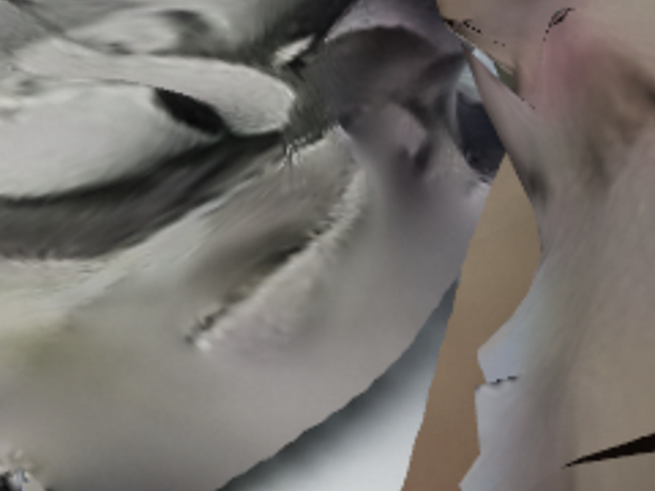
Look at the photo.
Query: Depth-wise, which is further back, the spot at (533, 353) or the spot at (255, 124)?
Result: spot at (255, 124)
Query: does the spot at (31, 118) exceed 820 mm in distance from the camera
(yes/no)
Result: No.
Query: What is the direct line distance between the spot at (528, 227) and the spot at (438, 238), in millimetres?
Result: 384
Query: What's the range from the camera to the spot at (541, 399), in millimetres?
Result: 153
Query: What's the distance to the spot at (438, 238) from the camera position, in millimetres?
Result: 620
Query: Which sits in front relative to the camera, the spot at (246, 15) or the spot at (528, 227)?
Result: spot at (528, 227)
